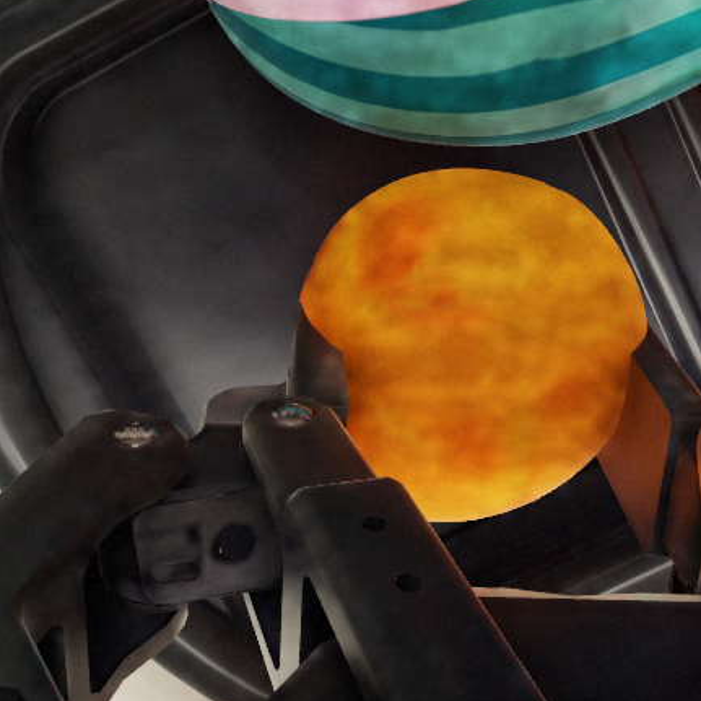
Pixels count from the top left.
1. Estimate, in the real 3D scene, the distance from the spot at pixel (x=342, y=259) to the plush orange at (x=474, y=368). Answer in cm. Roughly is fine. Use a full sentence.
Taking depth into account, the spot at pixel (x=342, y=259) and the plush orange at (x=474, y=368) are 3 cm apart.
2. Estimate, in the real 3D scene, the distance from the spot at pixel (x=308, y=526) to the spot at pixel (x=657, y=500). Answer in cm. Roughly is fine. Use a full sentence.
Taking depth into account, the spot at pixel (x=308, y=526) and the spot at pixel (x=657, y=500) are 6 cm apart.
3. Estimate, in the real 3D scene, the distance from the spot at pixel (x=113, y=679) to the spot at pixel (x=178, y=200). Answer in cm. Roughly is fine. Use a full sentence.
Taking depth into account, the spot at pixel (x=113, y=679) and the spot at pixel (x=178, y=200) are 11 cm apart.
4. Estimate, in the real 3D scene, the distance from the spot at pixel (x=308, y=160) to the spot at pixel (x=430, y=641). Answer in cm. Roughly is fine. Use a full sentence.
Taking depth into account, the spot at pixel (x=308, y=160) and the spot at pixel (x=430, y=641) are 13 cm apart.
5. how far away is the plush orange at (x=474, y=368) from the camera in this shot
Answer in cm. Roughly is fine. Use a full sentence.
The plush orange at (x=474, y=368) is at a depth of 14 cm.
6. I'd like the distance from the camera to the spot at pixel (x=113, y=679). Answer in cm. Roughly is fine. Use a full sentence.
Looking through the camera, the spot at pixel (x=113, y=679) is about 12 cm away.
7. From the camera, how far is the spot at pixel (x=657, y=500), in cm? Roughly is fine. Use a full sentence.
The spot at pixel (x=657, y=500) has a depth from the camera of 14 cm.
8. What's the depth of the spot at pixel (x=430, y=641) in this frame, in cm? Roughly is fine. Use a full sentence.
The camera's distance to the spot at pixel (x=430, y=641) comes out to 9 cm.
